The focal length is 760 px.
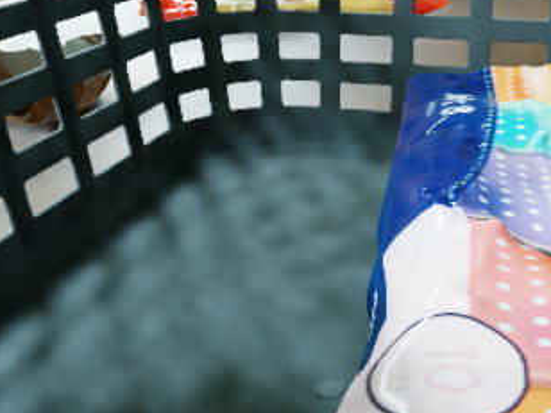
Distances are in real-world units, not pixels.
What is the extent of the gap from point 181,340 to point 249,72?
6.67 inches

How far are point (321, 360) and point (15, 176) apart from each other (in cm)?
11.8

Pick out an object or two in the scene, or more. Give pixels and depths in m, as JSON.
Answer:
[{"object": "grey plastic basket", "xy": [235, 235], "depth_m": 0.298}]

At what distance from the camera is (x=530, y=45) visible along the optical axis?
2.217ft

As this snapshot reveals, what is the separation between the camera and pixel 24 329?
249 mm

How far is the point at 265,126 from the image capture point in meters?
0.38

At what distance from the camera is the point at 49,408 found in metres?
0.21

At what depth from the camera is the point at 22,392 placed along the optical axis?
22.1cm

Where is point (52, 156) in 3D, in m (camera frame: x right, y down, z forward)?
(-0.076, -0.018, 0.282)

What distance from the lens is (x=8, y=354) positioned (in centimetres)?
23.8

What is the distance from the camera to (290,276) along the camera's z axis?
0.873 feet

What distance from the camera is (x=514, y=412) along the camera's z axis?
4.07 inches

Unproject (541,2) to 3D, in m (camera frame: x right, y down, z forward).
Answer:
(0.317, -0.244, 0.871)
